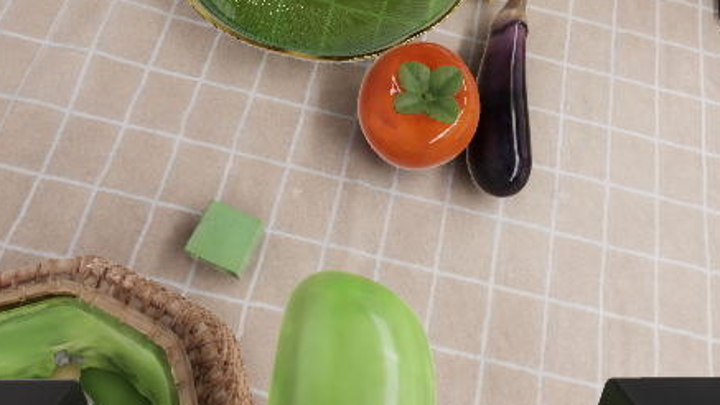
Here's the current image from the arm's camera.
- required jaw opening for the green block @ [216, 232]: 3.9 cm
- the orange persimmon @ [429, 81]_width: 7.9 cm
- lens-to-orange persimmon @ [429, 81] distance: 32.6 cm
